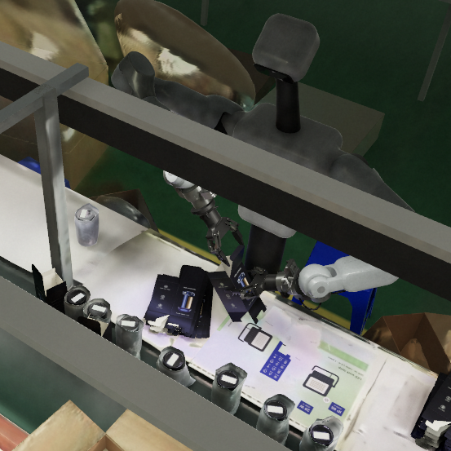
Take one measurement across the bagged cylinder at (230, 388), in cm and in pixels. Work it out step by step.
Actual size ≈ 8.5 cm
Endpoints: (212, 383), (241, 391)
Apparent size = √((241 − 212)² + (391 − 383)²) = 30 px
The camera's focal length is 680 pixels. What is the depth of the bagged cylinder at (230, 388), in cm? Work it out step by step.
Distance from the camera = focal length × actual size / apparent size = 680 × 8.5 / 30 = 192.7 cm
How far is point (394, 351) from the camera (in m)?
2.470
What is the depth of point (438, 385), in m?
1.998
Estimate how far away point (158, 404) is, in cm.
114.2
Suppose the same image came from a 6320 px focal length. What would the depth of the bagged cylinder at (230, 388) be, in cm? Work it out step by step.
Distance from the camera = focal length × actual size / apparent size = 6320 × 8.5 / 30 = 1790.7 cm
